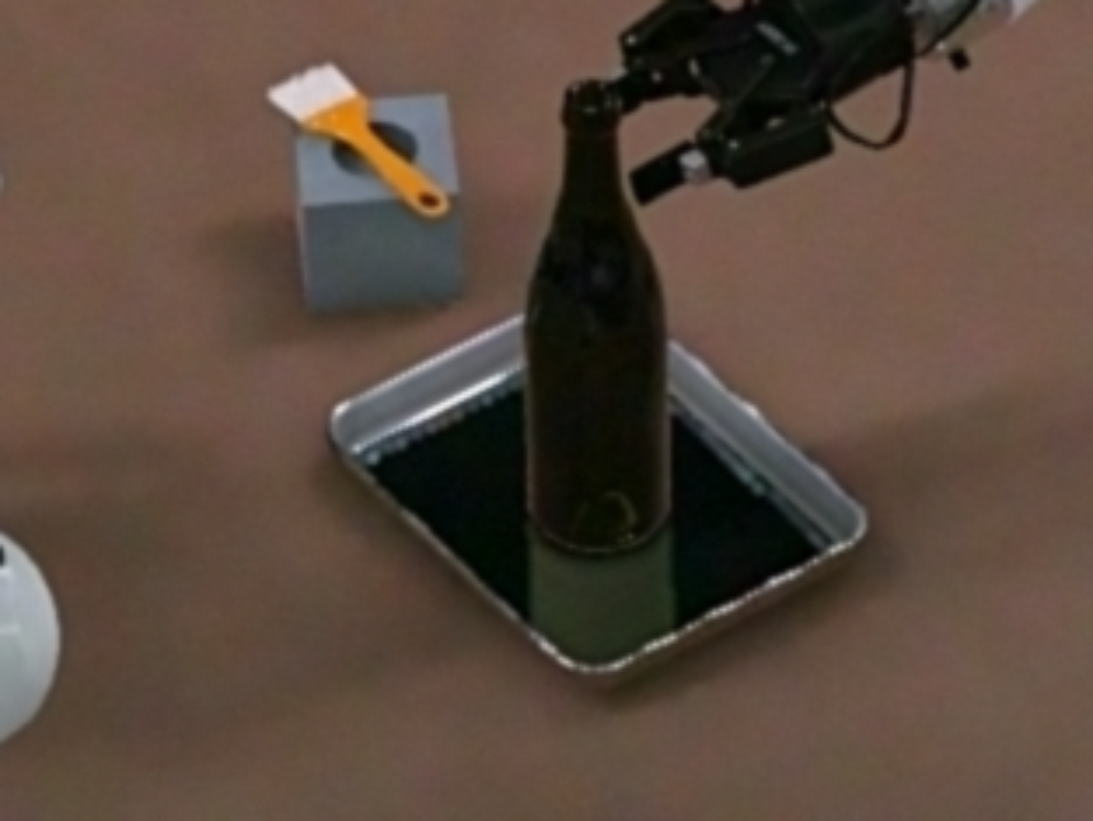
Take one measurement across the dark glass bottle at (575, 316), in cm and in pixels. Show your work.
Physical span ≈ 7.8 cm
Edge pixels: (523, 316), (666, 316)
Span in the image = 666 − 523 = 143 px
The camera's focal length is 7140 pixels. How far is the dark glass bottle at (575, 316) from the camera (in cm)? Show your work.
Depth = focal length × physical span ÷ span in the image = 7140 × 7.8 ÷ 143 = 389.5 cm
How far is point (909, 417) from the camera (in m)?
4.02
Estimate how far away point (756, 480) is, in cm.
398.1
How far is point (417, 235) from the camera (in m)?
4.08
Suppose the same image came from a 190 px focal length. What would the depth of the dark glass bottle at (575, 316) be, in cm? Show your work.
Depth = focal length × physical span ÷ span in the image = 190 × 7.8 ÷ 143 = 10.4 cm
